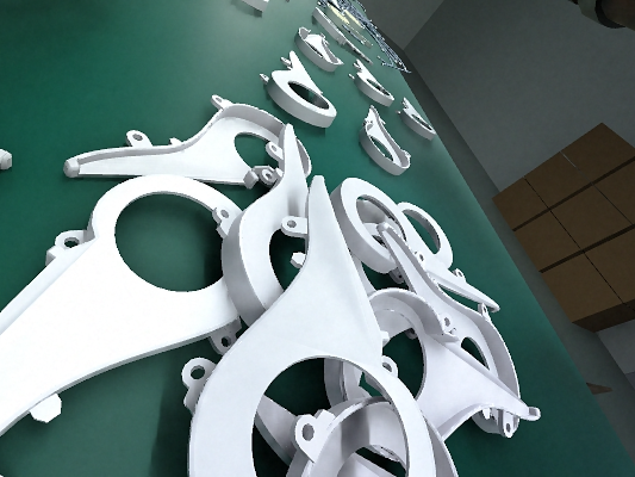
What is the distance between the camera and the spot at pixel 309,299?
3.0 inches
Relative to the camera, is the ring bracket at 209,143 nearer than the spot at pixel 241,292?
Nope
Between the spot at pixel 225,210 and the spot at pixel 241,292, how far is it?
1.0 inches
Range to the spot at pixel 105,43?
4.7 inches
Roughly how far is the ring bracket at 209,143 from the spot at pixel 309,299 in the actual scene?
3.0 inches
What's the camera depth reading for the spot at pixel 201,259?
3.6 inches
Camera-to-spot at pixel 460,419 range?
3.9 inches
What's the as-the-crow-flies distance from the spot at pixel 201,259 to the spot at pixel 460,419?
3.6 inches
